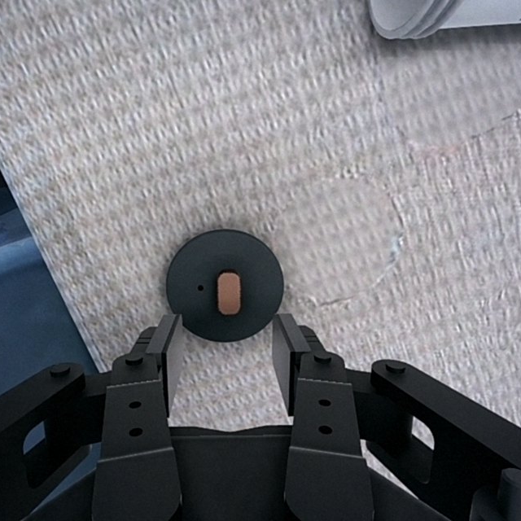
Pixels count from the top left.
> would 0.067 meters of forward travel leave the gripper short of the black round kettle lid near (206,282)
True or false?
false
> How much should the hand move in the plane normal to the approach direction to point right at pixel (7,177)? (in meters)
0.110 meters left, 0.062 meters up
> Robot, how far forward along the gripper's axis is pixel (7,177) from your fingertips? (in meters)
roughly 0.062 meters
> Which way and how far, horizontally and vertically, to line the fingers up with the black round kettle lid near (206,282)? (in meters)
0.010 meters left, 0.010 meters up
